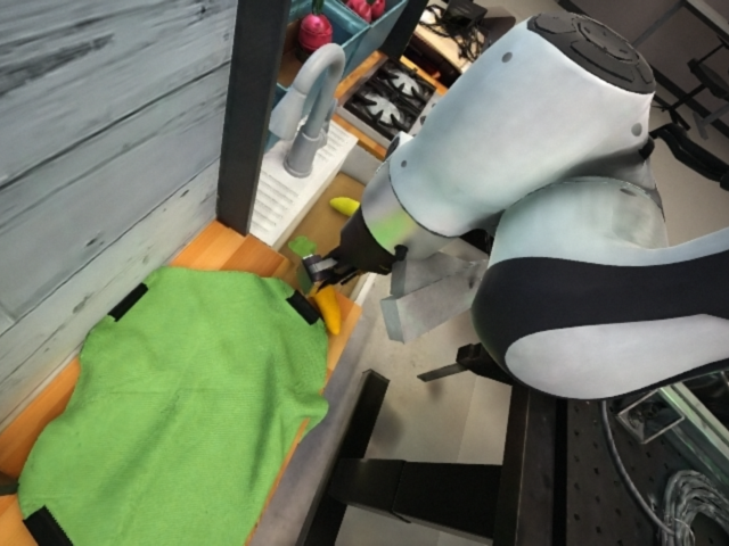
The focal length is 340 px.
(1) Camera-to-green towel at pixel (111, 452) range?
(a) 55.2 centimetres
(b) 29.9 centimetres
Solution: b
(2) Please identify which of the point at (371, 143) and the grey cable at pixel (655, 519) is nearest the camera.
(a) the point at (371, 143)
(b) the grey cable at pixel (655, 519)
Solution: b
(3) Compute the depth of the gray faucet at pixel (288, 123) in camera coordinates.
(a) 27.2 centimetres
(b) 38.7 centimetres
(c) 55.1 centimetres
(d) 78.5 centimetres
Solution: b
(4) What's the z-distance of the point at (329, 195) from the camera?
(a) 191.2 centimetres
(b) 315.2 centimetres
(c) 70.3 centimetres
(d) 115.9 centimetres
Solution: c
